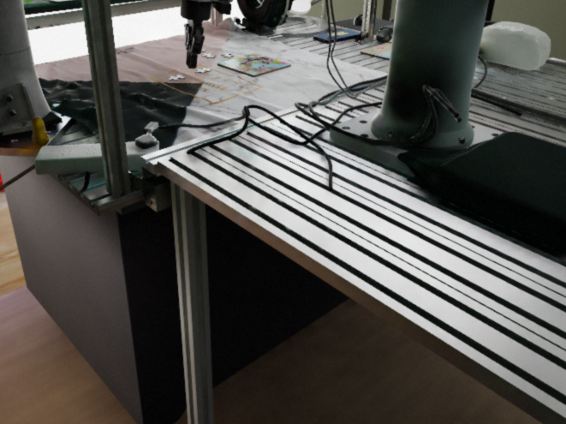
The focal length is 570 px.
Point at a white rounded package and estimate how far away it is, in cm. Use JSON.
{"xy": [520, 51], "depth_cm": 132.0}
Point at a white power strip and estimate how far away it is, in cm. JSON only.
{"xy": [75, 163], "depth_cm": 98.5}
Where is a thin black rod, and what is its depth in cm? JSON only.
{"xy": [480, 92], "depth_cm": 117.1}
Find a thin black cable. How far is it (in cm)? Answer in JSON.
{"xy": [312, 142], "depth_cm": 93.9}
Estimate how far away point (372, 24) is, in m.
1.804
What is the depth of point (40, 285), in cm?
158.7
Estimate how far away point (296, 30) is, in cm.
195.5
